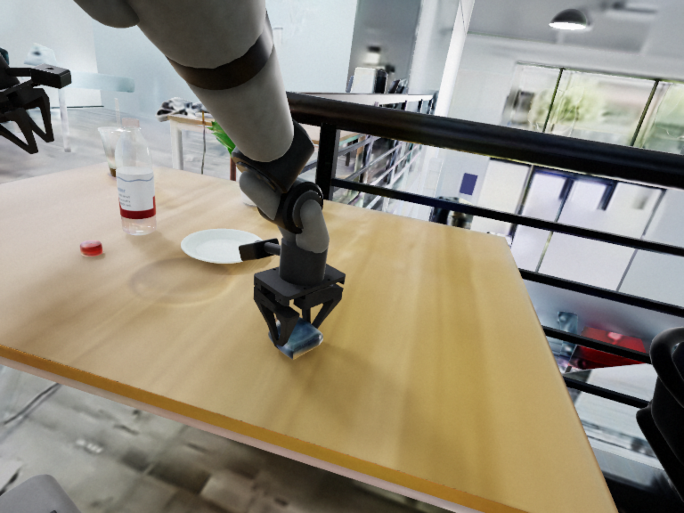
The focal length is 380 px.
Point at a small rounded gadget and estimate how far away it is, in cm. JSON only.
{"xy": [305, 342], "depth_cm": 49.5}
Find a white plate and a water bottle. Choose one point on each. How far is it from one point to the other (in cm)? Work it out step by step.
White plate: pixel (219, 248), depth ≈ 73.9 cm
Water bottle: pixel (134, 178), depth ≈ 69.4 cm
Gap in the image plane ≈ 18.7 cm
Depth gap = 73.9 − 69.4 = 4.5 cm
Total distance = √(gap in the image plane² + depth gap²) = √(18.7² + 4.5²) = 19.2 cm
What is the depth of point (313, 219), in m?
0.397
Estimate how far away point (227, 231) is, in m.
0.796
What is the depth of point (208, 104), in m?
0.248
